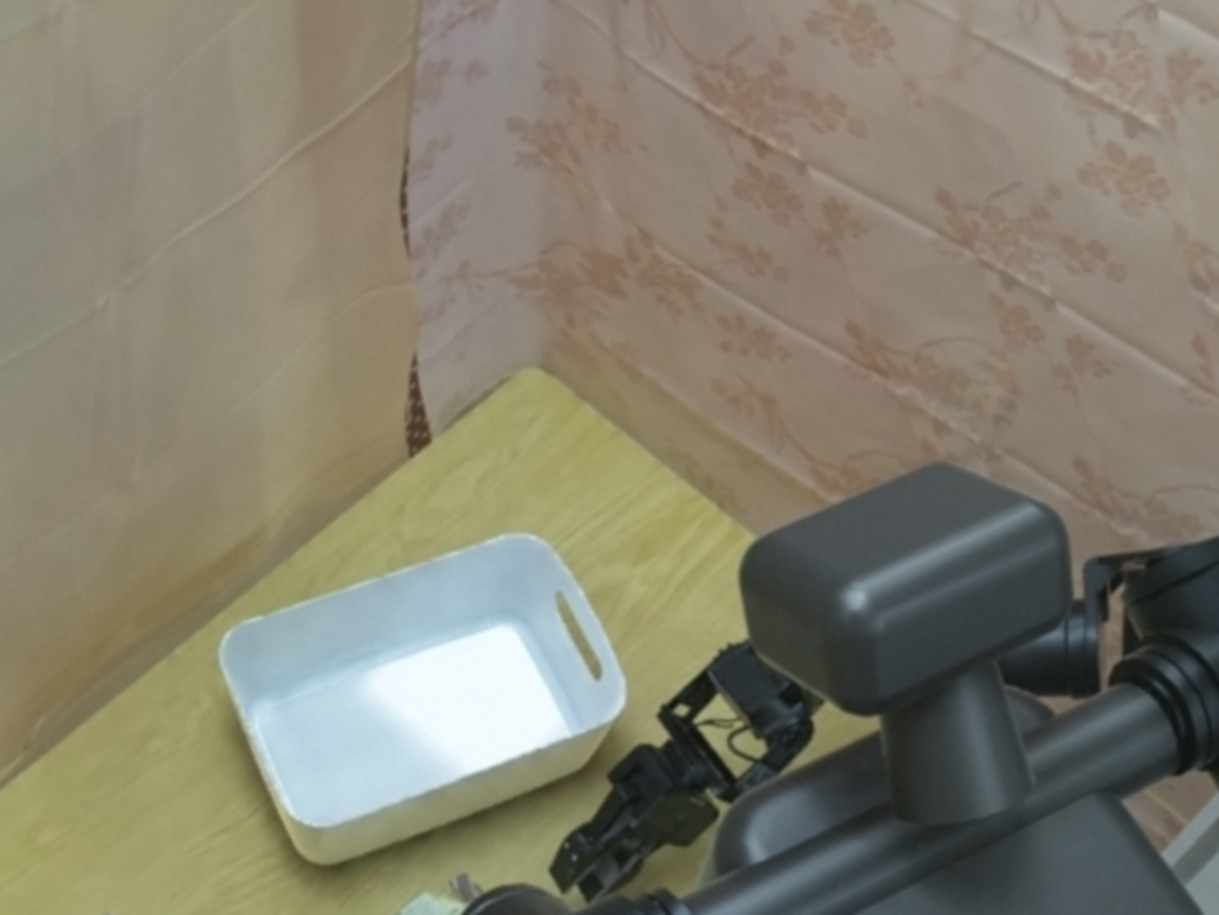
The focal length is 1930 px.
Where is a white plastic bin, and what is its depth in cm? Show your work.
Location: (335, 722)
Endpoints: (254, 756), (600, 626)
Apparent size = √((600 − 254)² + (756 − 626)²) = 370 px
True size ≈ 31.7 cm
Distance from the camera = focal length × true size ÷ apparent size = 1930 × 31.7 ÷ 370 = 165.4 cm
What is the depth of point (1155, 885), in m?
1.038
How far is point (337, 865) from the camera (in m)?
1.615
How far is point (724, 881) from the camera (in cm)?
100.3
